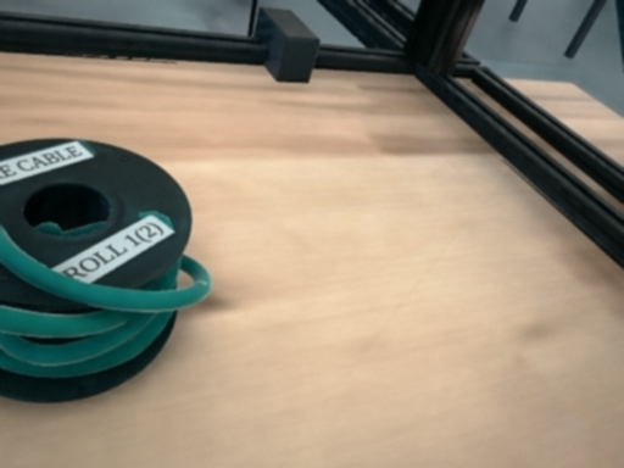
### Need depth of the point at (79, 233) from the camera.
~147mm

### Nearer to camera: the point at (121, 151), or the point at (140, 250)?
the point at (140, 250)

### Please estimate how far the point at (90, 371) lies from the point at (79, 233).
~38mm

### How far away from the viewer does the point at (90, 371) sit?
~147mm

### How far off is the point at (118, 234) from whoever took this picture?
~140mm

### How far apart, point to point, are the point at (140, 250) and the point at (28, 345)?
~36mm

